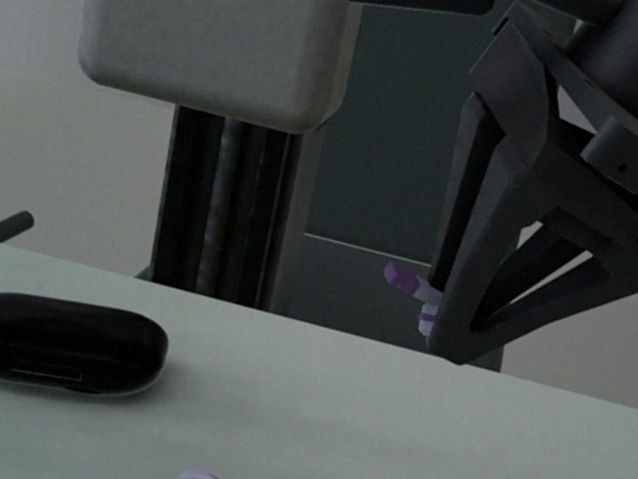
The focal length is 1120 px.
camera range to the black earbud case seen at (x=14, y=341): 48.1 centimetres
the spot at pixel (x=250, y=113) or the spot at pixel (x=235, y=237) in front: the spot at pixel (x=250, y=113)
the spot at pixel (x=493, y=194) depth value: 32.3 centimetres
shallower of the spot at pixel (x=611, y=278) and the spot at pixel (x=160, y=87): the spot at pixel (x=611, y=278)
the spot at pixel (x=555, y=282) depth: 35.3 centimetres
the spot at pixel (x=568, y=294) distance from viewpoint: 34.5 centimetres
